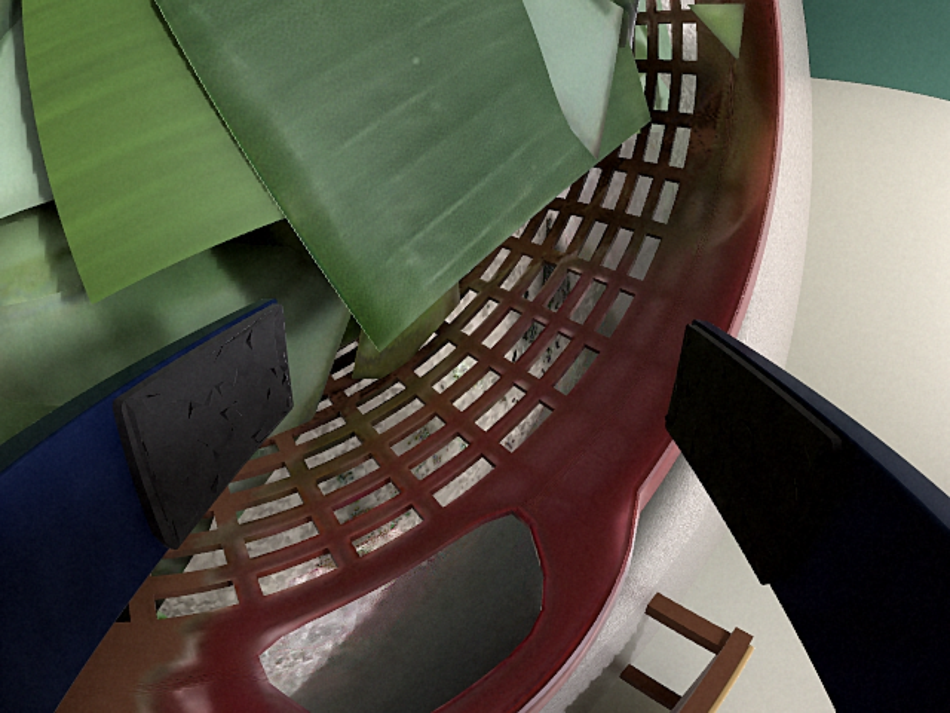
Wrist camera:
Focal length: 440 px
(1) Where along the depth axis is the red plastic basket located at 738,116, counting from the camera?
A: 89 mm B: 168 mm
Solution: B: 168 mm
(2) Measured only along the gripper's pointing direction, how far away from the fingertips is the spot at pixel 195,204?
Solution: 6 mm
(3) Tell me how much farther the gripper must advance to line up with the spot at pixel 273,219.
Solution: 19 mm
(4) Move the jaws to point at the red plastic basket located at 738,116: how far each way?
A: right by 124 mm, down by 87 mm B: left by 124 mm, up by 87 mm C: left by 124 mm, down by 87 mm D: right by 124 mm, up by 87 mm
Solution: D: right by 124 mm, up by 87 mm
